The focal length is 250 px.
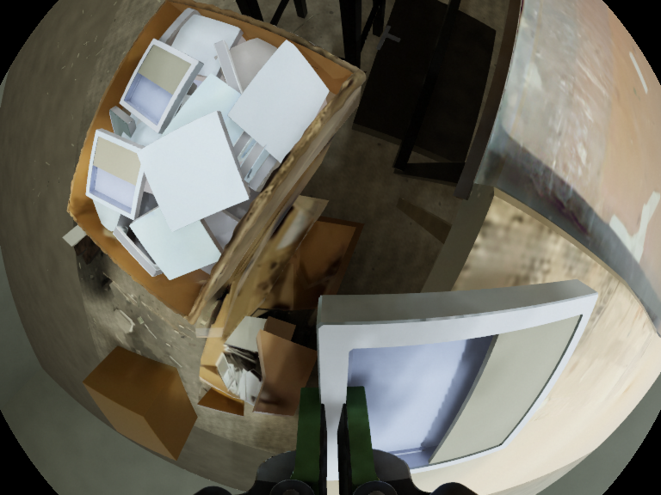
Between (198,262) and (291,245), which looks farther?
(291,245)

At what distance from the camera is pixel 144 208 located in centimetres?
36.6

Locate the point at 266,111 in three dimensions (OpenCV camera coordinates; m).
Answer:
(-0.082, -0.175, 0.286)

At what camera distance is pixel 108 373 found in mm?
1072

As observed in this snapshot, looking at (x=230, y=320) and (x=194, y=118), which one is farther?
(x=230, y=320)

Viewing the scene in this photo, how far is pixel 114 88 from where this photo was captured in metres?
0.27

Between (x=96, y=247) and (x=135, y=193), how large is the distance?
1294 millimetres

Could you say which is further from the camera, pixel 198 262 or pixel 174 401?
pixel 174 401

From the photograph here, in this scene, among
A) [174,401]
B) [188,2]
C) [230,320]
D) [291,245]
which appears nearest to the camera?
[188,2]

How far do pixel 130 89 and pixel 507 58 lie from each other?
482 mm

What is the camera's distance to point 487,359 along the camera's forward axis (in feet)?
0.24

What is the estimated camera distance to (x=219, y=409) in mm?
1251

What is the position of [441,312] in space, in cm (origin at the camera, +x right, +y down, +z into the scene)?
(3.2, 1.9, 6.7)

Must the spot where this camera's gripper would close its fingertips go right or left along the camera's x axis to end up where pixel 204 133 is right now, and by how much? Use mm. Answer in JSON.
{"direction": "left", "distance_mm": 153}

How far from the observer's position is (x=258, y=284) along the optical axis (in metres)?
0.91

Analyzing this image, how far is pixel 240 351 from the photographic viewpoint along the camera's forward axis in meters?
1.02

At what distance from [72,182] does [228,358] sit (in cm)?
97.9

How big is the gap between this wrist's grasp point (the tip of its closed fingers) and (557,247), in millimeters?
141

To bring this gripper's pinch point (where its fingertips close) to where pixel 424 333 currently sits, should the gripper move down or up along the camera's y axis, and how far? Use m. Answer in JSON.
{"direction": "up", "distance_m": 0.038}

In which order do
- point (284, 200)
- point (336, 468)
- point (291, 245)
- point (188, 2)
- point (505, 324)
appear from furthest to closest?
1. point (291, 245)
2. point (284, 200)
3. point (188, 2)
4. point (336, 468)
5. point (505, 324)

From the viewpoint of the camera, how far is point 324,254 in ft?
2.96

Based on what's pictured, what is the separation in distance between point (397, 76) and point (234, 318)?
3.573 ft

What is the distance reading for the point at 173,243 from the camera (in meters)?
0.34

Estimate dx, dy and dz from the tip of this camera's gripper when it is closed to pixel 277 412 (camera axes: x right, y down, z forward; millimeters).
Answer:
(-200, 559, 716)

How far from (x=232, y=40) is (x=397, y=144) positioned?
2.406ft

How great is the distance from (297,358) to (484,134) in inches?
28.89

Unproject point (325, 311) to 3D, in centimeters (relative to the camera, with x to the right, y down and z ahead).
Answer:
(-0.1, 1.8, 7.0)
